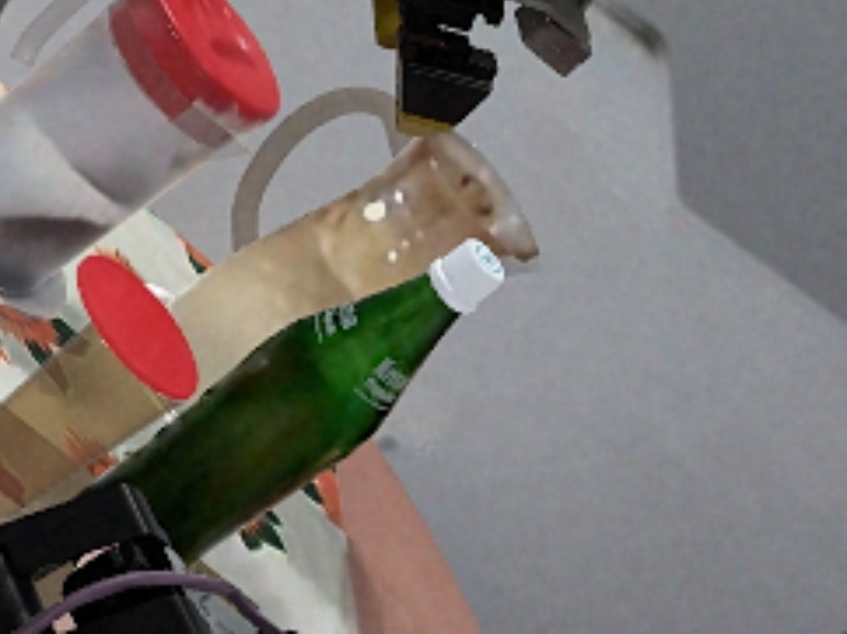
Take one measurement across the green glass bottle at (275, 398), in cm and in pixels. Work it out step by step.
Actual size ≈ 8.6 cm
Edges: (241, 357), (332, 468)
Size in pixels = √((332 - 241)² + (468 - 357)²) = 144 px
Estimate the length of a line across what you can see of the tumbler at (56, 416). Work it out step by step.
Actual size ≈ 6.5 cm
Edges: (28, 374), (88, 465)
Size in pixels = √((88 - 28)² + (465 - 374)²) = 109 px
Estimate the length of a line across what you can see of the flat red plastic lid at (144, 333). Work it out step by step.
Actual size ≈ 10.5 cm
Edges: (77, 266), (195, 385)
Size in pixels = √((195 - 77)² + (385 - 266)²) = 168 px
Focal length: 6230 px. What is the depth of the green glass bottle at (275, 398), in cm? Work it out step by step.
Distance = focal length · actual size / size in pixels = 6230 · 8.6 / 144 = 372.1 cm
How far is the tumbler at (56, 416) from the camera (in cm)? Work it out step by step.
Distance = focal length · actual size / size in pixels = 6230 · 6.5 / 109 = 371.5 cm
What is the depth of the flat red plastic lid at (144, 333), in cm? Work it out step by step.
Distance = focal length · actual size / size in pixels = 6230 · 10.5 / 168 = 389.4 cm
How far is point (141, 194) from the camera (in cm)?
392.6
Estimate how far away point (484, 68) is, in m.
3.788
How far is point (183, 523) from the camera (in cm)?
377.0
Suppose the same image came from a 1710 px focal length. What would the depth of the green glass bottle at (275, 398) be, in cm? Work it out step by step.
Distance = focal length · actual size / size in pixels = 1710 · 8.6 / 144 = 102.1 cm
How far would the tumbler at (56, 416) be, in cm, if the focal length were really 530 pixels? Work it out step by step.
Distance = focal length · actual size / size in pixels = 530 · 6.5 / 109 = 31.6 cm
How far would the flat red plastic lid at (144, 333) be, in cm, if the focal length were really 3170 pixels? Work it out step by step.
Distance = focal length · actual size / size in pixels = 3170 · 10.5 / 168 = 198.1 cm
